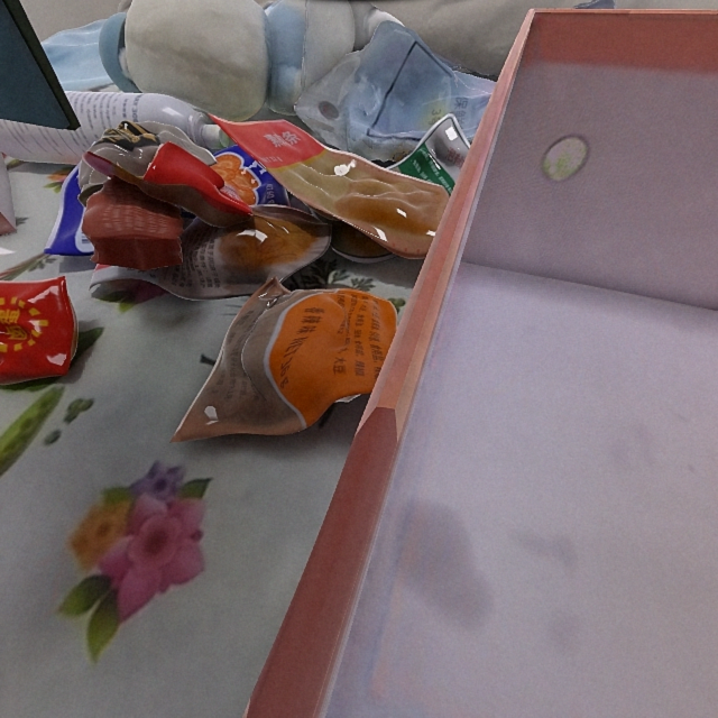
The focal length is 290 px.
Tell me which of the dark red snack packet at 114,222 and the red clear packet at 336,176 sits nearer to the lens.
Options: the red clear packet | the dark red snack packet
the dark red snack packet
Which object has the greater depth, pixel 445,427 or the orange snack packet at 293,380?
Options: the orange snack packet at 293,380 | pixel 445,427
pixel 445,427
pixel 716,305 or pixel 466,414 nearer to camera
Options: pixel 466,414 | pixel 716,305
pixel 466,414
